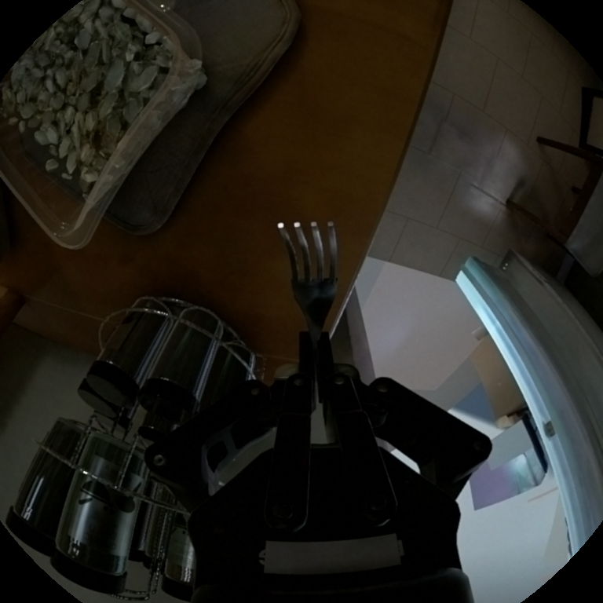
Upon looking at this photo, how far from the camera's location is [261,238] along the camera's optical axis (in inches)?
7.45

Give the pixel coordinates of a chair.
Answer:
[586,240]

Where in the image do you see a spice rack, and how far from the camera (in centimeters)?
(118, 482), 7.8 centimeters

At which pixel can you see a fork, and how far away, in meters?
(319, 297), 0.127 meters

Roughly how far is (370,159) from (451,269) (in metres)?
1.305

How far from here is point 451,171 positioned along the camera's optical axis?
88.7 centimetres

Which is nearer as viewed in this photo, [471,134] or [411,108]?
[411,108]

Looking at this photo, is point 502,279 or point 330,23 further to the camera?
point 502,279

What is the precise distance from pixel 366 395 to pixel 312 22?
0.209m

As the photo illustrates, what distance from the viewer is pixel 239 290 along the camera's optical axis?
0.222 m

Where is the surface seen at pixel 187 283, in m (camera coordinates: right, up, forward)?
(-0.104, 0.016, 0.218)

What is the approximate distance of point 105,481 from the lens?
76 mm

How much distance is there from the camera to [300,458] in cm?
6.8

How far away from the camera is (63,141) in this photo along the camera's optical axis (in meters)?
0.087

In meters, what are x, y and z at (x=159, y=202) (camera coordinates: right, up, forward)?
(-0.102, 0.072, 0.157)

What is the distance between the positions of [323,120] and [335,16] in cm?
7.5

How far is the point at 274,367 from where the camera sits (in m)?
0.298

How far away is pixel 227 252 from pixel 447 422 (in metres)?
0.186

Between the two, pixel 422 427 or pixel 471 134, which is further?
pixel 471 134

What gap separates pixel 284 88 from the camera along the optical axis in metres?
0.119
